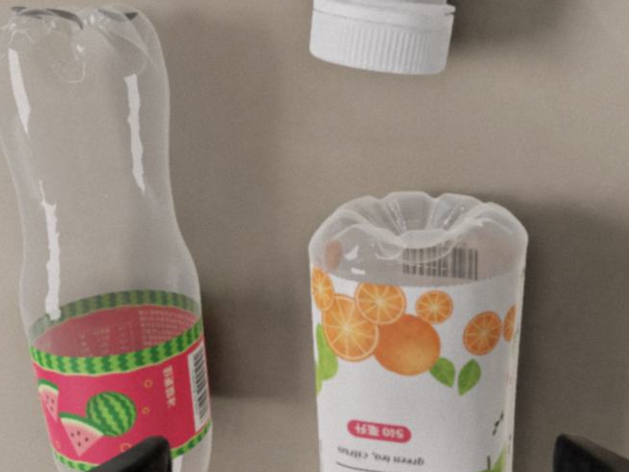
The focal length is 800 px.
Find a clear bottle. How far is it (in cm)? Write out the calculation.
Location: (88, 263)
Endpoints: (19, 285), (192, 259)
Size in the image = √((192 − 19)² + (285 − 259)²) = 175 px
True size ≈ 5.9 cm
Distance from the camera = focal length × true size ÷ size in the image = 800 × 5.9 ÷ 175 = 27.0 cm
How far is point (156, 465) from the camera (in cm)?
18.0
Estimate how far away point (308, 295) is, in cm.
30.3
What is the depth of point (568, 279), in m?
0.269
